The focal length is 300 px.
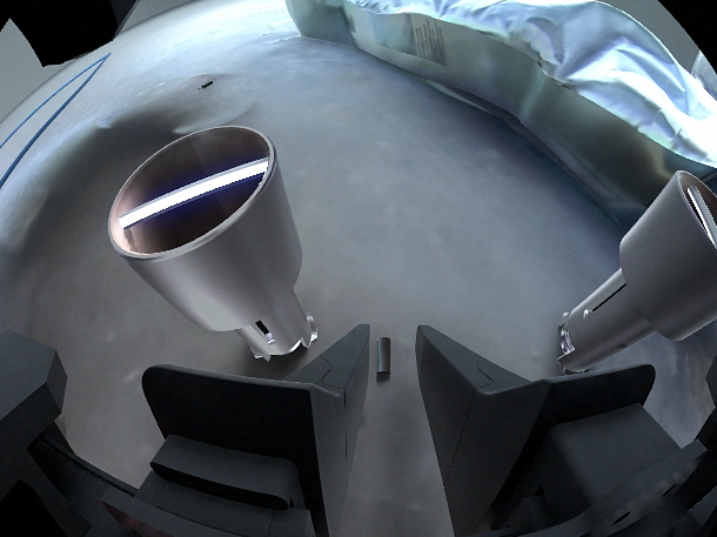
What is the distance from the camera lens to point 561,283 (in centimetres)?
13.5

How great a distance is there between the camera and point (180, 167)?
0.064m

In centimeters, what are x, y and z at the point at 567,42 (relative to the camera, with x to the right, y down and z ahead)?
(14.6, -16.0, 13.1)

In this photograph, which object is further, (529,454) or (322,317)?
(322,317)

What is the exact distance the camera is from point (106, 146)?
0.774 feet

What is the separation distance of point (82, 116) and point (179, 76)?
0.230m

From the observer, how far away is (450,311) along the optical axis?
12.9 cm

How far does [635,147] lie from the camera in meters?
0.113

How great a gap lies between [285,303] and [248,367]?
50 millimetres

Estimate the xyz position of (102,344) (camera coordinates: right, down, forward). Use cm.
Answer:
(-14.2, 4.2, 12.0)

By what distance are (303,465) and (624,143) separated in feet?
0.704

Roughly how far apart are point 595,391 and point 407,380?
0.281ft

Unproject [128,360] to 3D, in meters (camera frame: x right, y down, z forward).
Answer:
(-0.117, 0.046, 0.116)

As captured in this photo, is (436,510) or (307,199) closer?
(436,510)

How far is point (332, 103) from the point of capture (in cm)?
23.8

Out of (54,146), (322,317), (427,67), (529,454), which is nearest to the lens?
(529,454)

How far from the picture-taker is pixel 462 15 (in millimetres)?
168

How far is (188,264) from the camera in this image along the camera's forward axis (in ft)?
0.143

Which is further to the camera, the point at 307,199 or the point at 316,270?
the point at 307,199

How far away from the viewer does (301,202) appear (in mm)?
170

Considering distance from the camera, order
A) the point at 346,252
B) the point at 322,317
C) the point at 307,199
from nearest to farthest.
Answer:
the point at 322,317 < the point at 346,252 < the point at 307,199

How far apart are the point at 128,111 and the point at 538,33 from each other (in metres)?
0.471

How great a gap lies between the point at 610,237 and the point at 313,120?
24.1 cm
